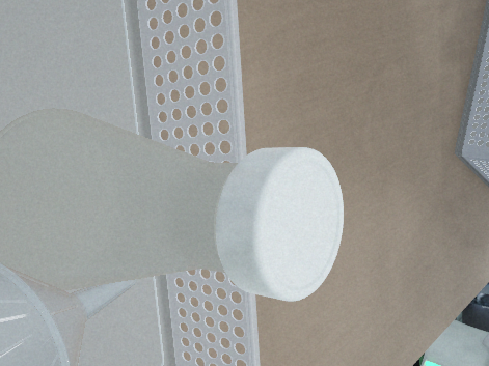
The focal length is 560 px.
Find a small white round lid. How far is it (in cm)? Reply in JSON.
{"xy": [292, 207], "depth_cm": 19.0}
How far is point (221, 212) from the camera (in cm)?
18.8
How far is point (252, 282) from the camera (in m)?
0.190
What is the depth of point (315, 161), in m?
0.194
